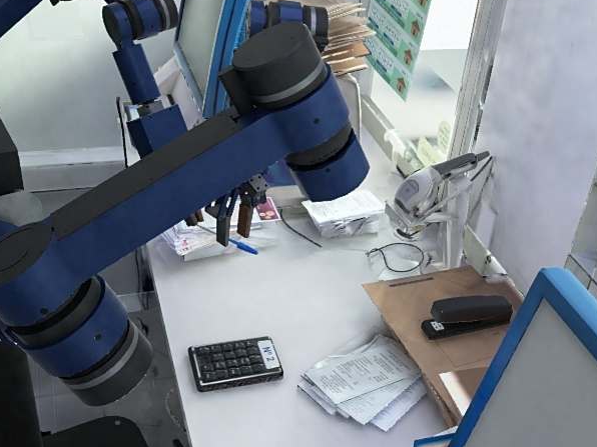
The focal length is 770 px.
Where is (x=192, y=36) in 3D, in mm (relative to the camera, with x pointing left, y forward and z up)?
(209, 1568, 372)

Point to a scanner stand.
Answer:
[447,241]

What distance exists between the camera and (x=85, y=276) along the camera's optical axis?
0.685 m

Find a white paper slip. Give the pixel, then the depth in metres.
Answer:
[394,369], 1.246 metres

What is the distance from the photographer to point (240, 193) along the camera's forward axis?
1.158 m

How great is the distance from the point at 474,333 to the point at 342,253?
36.9 centimetres

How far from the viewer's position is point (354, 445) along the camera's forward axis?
113.3cm

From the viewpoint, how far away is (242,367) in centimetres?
123.1

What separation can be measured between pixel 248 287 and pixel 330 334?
0.619 ft

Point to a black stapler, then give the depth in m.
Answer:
(459,318), 1.221 m

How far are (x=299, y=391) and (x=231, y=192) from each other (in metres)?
0.334

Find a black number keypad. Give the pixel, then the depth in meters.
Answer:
(257,365), 1.237 meters

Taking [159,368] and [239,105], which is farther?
[159,368]

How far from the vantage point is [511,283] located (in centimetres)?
138.2

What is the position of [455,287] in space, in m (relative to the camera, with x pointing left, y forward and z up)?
(-0.278, 1.359, -0.114)

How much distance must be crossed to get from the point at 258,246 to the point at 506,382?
35.06 inches

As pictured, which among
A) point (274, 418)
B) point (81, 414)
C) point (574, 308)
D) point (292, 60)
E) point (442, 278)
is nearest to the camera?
point (574, 308)

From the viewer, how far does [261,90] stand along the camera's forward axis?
670 mm

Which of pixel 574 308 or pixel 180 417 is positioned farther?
pixel 180 417

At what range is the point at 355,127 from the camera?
5.048 ft

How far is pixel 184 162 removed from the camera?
2.208ft
